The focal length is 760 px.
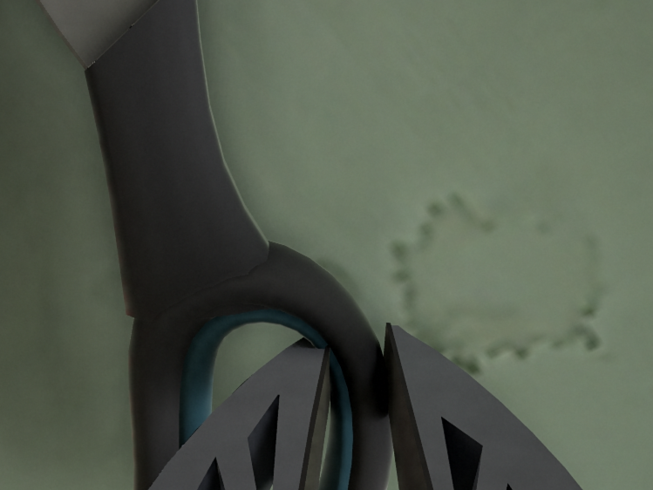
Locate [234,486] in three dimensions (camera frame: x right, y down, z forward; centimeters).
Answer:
(-1.0, 2.6, 8.3)

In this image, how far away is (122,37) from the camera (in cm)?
8.2

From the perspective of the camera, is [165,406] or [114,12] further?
[165,406]

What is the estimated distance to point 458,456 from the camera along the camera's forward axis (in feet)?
0.309

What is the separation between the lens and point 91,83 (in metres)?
0.085

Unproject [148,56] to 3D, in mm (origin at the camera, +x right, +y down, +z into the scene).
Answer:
(-19, -21, 83)

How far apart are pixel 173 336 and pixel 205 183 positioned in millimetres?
23

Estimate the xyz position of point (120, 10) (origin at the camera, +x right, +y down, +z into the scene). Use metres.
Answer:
(-0.022, -0.026, 0.083)

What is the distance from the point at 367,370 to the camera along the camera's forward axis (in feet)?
0.347

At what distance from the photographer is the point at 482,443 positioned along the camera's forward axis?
0.292 ft

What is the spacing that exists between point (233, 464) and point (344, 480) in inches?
1.41

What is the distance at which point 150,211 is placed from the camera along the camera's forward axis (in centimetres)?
9.3

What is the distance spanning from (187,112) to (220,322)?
0.030 metres

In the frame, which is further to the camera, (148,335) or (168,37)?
(148,335)

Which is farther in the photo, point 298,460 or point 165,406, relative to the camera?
point 165,406

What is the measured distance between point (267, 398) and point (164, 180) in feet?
0.098

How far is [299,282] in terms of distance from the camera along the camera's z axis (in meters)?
0.099

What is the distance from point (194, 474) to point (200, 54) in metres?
0.047

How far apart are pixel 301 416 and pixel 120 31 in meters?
0.049

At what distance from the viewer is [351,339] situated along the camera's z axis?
0.103m

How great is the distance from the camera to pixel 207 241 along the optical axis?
0.095m
